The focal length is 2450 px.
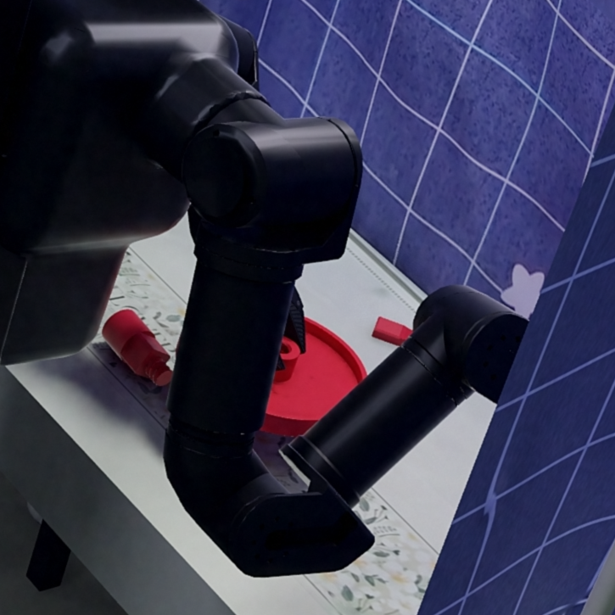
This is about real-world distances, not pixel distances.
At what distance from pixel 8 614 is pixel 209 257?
1.40 metres

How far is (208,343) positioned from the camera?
202.3 cm

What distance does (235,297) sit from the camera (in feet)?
6.58

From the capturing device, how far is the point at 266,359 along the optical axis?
6.683 ft

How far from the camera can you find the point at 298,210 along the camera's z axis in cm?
200.2

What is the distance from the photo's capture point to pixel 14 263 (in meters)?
2.09

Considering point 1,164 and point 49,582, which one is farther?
point 49,582

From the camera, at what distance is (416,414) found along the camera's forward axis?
2134 millimetres

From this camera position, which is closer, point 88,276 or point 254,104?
point 254,104

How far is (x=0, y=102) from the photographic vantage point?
1992 mm

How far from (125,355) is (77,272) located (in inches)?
14.28

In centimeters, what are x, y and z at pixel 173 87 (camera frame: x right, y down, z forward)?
(-11.1, -18.1, 202.3)

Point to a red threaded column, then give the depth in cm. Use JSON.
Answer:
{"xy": [148, 360], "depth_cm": 250.3}

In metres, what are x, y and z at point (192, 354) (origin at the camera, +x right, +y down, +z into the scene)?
(-0.095, 0.039, 2.034)

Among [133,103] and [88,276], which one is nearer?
[133,103]

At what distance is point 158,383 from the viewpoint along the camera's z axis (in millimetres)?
2495

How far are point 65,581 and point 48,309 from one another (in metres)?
1.28

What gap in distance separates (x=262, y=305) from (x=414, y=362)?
0.616ft
